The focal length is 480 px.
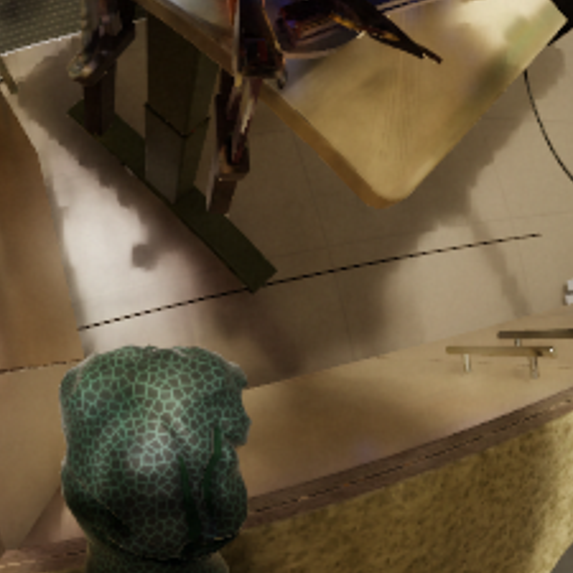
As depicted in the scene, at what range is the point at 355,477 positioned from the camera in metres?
0.23

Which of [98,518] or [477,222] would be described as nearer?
[98,518]

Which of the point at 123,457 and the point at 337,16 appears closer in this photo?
the point at 123,457

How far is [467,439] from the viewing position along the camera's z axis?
0.25 m

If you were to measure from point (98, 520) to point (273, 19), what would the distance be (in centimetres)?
35.6

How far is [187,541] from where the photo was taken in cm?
12.4

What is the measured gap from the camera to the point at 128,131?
3.329 ft

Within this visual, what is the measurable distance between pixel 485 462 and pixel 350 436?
8.42 inches

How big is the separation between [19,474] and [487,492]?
0.33 metres

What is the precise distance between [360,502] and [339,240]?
98.5 cm

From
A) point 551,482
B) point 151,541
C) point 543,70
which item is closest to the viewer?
point 151,541

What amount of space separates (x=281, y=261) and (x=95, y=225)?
426 millimetres

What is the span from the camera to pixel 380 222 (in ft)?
3.93

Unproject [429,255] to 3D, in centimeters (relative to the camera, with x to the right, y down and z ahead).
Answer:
(37.2, -8.8, 122.8)

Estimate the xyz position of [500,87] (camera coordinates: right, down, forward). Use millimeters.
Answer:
(208, -190, 406)

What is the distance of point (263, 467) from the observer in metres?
0.38

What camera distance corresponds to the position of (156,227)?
1.04 metres

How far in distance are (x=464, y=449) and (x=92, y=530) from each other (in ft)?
0.62

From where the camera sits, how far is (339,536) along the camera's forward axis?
7.76 inches

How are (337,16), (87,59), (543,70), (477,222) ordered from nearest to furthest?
1. (337,16)
2. (87,59)
3. (477,222)
4. (543,70)

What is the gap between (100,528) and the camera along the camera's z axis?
0.13 m

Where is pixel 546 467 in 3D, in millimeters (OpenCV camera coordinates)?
(154, 90, 236)

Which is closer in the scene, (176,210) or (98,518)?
(98,518)
